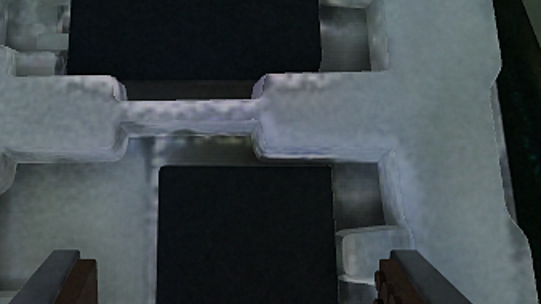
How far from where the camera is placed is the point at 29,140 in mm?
122

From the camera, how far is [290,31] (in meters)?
0.136

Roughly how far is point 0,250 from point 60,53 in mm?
47

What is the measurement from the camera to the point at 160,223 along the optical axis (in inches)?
4.92

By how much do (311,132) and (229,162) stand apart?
2.0 centimetres

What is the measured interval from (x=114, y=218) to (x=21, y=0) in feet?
0.189

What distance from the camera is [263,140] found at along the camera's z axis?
0.419ft

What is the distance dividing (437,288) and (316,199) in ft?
0.148

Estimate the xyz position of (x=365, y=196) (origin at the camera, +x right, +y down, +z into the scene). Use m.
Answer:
(0.021, 0.010, 0.135)

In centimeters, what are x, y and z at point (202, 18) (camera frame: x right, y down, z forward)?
(-1.6, -3.1, 13.5)

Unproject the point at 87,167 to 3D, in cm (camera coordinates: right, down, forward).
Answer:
(-4.2, 0.3, 13.0)

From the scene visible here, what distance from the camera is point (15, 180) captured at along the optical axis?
128 mm

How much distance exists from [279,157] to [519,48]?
0.543 feet

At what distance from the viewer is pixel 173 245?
12.5 centimetres

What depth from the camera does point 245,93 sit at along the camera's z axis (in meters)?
0.137

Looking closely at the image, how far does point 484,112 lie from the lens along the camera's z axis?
0.437 feet

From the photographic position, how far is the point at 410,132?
5.14 inches
